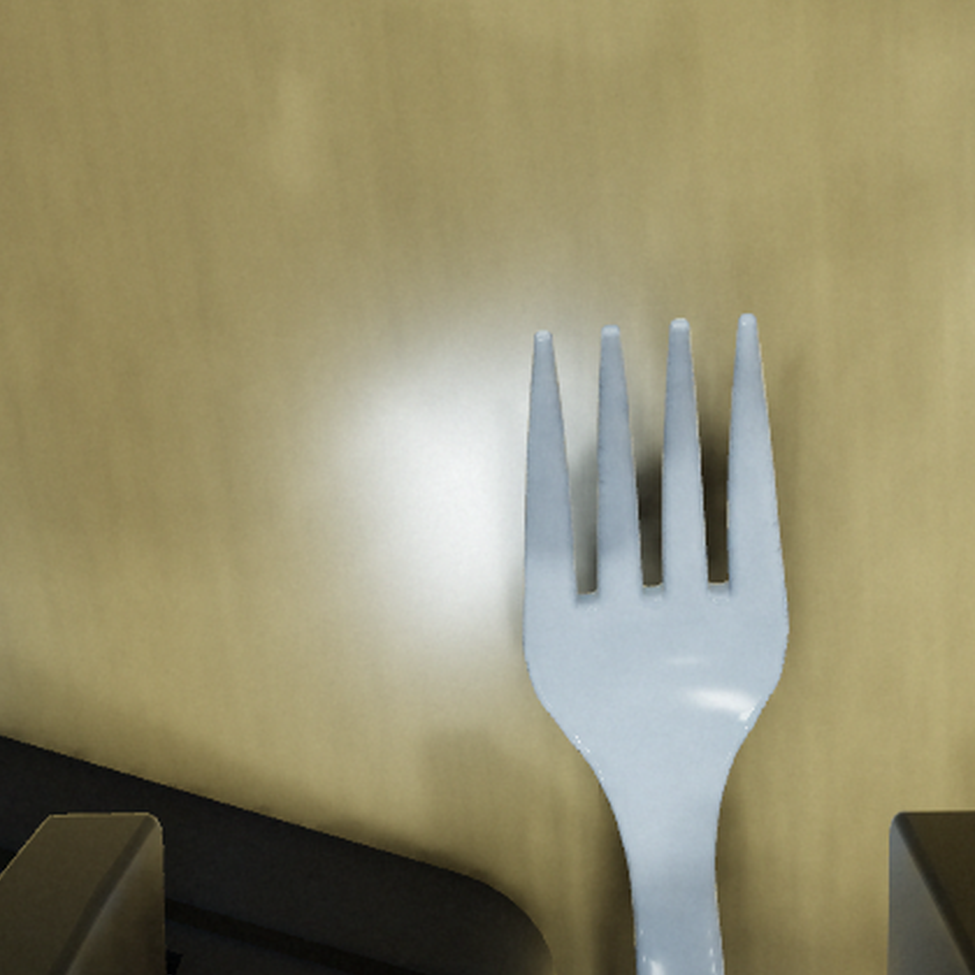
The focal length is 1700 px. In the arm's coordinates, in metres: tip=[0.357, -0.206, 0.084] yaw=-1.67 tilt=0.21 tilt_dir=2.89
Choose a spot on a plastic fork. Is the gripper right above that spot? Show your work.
Plastic fork: pixel (644, 725)
Spot straight below the gripper: (551, 616)
Error right in the picture ≈ 0.008 m
Error up in the picture ≈ -0.013 m
Picture right, in the arm's axes = (cos(yaw), sin(yaw)) = (cos(-1.67), sin(-1.67)) = (-0.099, -0.995)
Picture up, in the arm's axes = (-sin(yaw), cos(yaw)) = (0.995, -0.099)
Move = error right × picture right + error up × picture up = 0.008 × (-0.099, -0.995) + (-0.013) × (0.995, -0.099) = (-0.014, -0.007) m
Target = tip + move = (0.357, -0.206) + (-0.014, -0.007) = (0.343, -0.213) m
Length of the move = √((-0.014)² + (-0.007)²) = 0.016 m
Lined up (within 0.02 m)? 0.016 < 0.02, so yes
